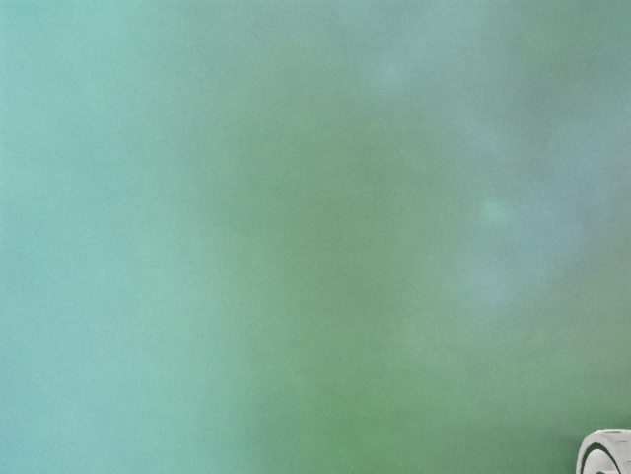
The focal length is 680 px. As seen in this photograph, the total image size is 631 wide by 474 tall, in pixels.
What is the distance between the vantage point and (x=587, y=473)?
2.187 ft

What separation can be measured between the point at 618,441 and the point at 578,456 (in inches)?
3.56

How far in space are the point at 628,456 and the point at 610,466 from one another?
0.320ft

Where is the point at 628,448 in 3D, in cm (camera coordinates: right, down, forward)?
(27.0, 18.2, 58.4)

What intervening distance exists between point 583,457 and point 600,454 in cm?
2.1

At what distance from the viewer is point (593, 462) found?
0.660 m

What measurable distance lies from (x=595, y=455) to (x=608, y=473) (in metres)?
0.039

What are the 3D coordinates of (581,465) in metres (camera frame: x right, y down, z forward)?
(0.263, 0.226, 0.671)

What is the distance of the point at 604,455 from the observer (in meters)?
0.652

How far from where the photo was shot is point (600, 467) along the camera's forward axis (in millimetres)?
663

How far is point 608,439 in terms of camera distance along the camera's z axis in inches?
23.70

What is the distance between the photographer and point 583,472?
666mm

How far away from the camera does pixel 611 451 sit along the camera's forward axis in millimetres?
594

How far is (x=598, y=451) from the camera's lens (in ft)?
2.112

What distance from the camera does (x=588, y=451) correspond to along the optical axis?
25.69 inches

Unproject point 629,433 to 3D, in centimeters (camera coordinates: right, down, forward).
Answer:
(28.3, 17.6, 61.1)
